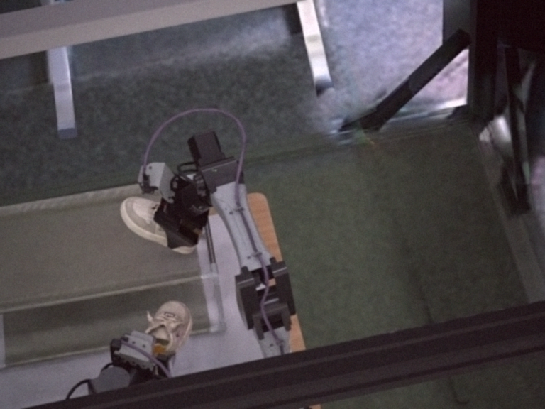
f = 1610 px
From where the picture was taken, the spot at pixel (521,325) is about 149 centimeters away.
The distance from the camera to the spot at pixel (40,402) is 320 centimeters.
Looking at the spot at pixel (118,375) and the spot at pixel (59,19), the one further back is the spot at pixel (118,375).
From the viewpoint of this photo, the spot at pixel (323,383) is 147 centimeters away.
From the viewpoint of this photo, the spot at pixel (266,338) is 285 centimeters away.
In this image, the depth of the spot at pixel (161,174) is roughly 299 centimeters.
